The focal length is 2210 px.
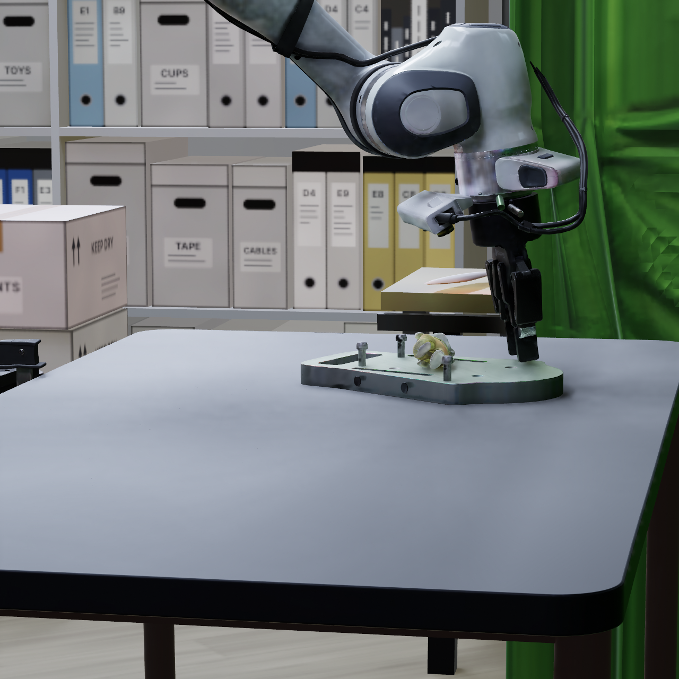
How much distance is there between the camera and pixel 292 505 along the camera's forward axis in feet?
5.684

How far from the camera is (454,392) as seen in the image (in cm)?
220.6

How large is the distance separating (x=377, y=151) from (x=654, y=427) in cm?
45.2

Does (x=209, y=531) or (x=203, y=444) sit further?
(x=203, y=444)

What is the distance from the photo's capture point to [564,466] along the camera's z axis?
1888 millimetres

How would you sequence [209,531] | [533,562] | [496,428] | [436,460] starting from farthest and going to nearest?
[496,428]
[436,460]
[209,531]
[533,562]

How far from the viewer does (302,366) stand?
234.1 centimetres

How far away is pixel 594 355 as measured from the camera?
255.9 centimetres

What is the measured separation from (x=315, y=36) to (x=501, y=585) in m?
0.986

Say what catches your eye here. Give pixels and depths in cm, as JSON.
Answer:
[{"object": "thick plate", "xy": [367, 371], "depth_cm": 228.8}, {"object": "white bunny toy", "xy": [433, 349], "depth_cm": 228.9}]

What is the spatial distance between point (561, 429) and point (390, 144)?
0.373 metres

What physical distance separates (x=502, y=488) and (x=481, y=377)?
46.0 centimetres

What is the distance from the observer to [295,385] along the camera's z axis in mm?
2339

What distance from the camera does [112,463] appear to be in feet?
6.258

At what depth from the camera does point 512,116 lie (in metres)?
2.276

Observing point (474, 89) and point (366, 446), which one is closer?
point (366, 446)

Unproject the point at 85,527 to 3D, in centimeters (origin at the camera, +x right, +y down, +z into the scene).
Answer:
(-19.0, 14.0, 165.7)

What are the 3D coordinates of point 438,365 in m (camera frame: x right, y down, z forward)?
(0.103, 0.027, 2.284)
